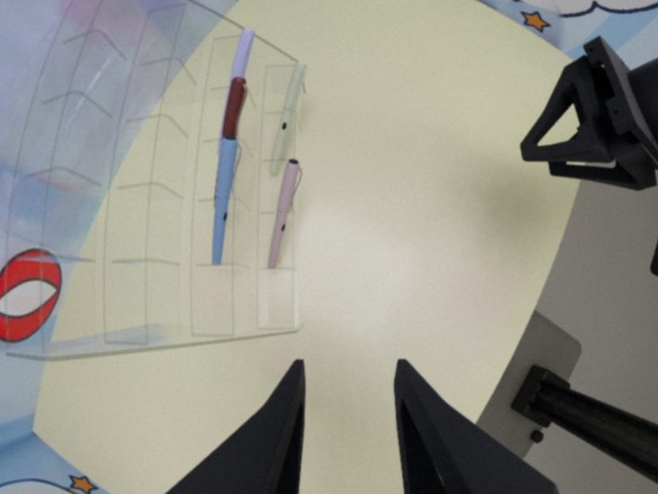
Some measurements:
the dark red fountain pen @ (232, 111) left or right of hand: left
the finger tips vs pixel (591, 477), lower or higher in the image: higher
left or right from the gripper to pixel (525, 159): right
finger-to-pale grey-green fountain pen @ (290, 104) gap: 329 millimeters
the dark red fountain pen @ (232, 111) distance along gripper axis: 224 millimeters
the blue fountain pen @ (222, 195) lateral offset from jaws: left: 102 millimeters
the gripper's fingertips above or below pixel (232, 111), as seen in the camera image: below
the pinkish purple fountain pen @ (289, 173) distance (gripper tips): 246 millimeters
